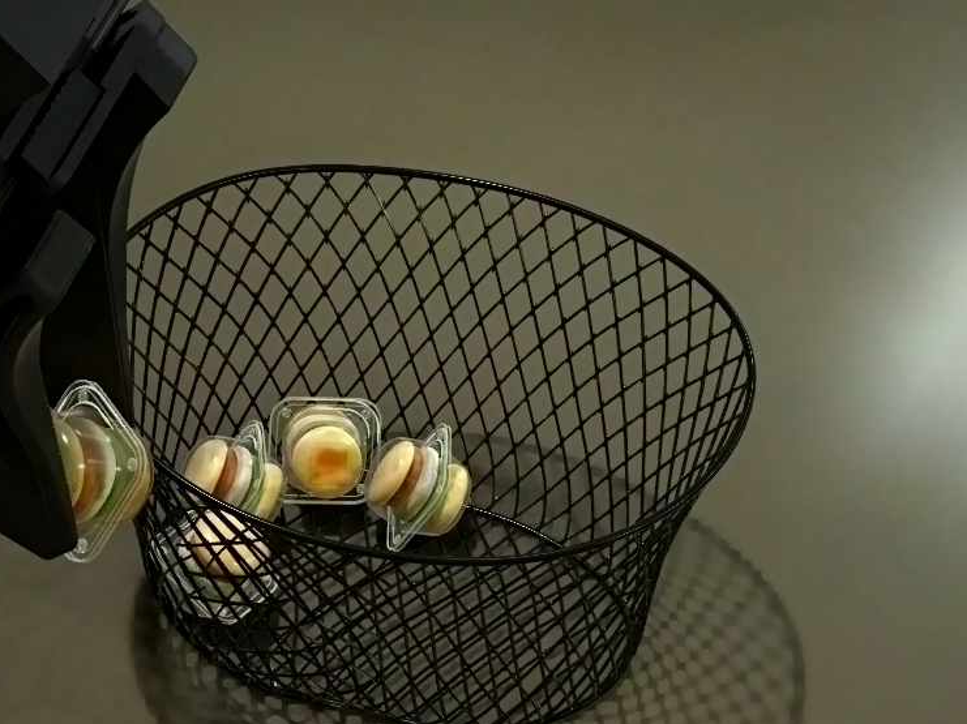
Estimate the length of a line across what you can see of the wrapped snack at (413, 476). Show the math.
Physical span ≈ 3.4 cm
Edge pixels: (397, 437), (437, 536)
Apparent span = sqrt((437 - 397)^2 + (536 - 437)^2) = 107 px
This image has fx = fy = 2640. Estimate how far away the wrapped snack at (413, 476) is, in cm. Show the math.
Depth = focal length * physical span / apparent span = 2640 * 3.4 / 107 = 83.9 cm
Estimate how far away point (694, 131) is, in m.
1.071
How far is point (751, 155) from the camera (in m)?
1.064
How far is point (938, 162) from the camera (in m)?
1.081
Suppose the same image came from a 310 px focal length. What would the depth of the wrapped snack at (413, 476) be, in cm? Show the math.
Depth = focal length * physical span / apparent span = 310 * 3.4 / 107 = 9.9 cm
